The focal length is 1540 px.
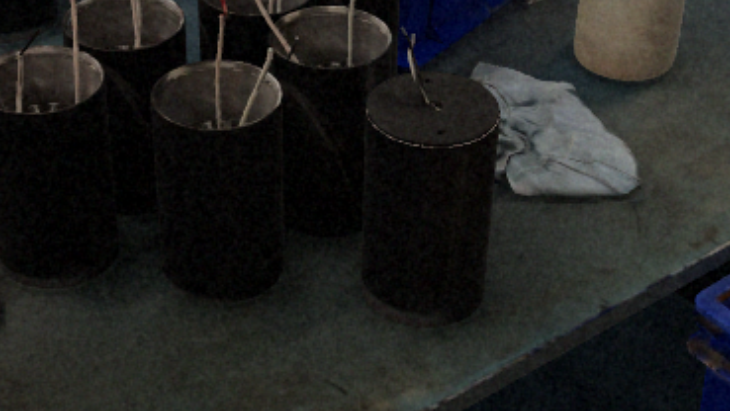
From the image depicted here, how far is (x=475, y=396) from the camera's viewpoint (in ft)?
3.659

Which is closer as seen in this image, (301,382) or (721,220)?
(301,382)

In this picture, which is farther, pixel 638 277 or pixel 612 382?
pixel 612 382

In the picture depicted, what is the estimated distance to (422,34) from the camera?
146.5 centimetres

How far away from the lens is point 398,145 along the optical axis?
106.3 centimetres

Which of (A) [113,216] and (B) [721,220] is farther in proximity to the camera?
(B) [721,220]

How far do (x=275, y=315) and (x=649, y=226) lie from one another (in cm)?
32.2

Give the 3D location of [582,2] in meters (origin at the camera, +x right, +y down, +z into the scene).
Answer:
(0.202, -0.188, 1.428)

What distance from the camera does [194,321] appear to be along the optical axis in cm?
115.5

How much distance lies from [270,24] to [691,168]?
401 millimetres

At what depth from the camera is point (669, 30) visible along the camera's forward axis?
1.414 meters

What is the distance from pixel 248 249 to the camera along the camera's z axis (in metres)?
1.148

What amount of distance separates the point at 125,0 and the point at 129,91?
9.6 centimetres

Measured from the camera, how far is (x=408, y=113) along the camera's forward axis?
3.557ft

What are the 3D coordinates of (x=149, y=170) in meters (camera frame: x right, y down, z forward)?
(-0.173, -0.028, 1.234)

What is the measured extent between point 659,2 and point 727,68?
11.9cm

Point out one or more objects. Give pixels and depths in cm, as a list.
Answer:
- closed black cylinder [412, 251]: 111.3 cm

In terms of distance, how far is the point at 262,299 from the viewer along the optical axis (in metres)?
1.177
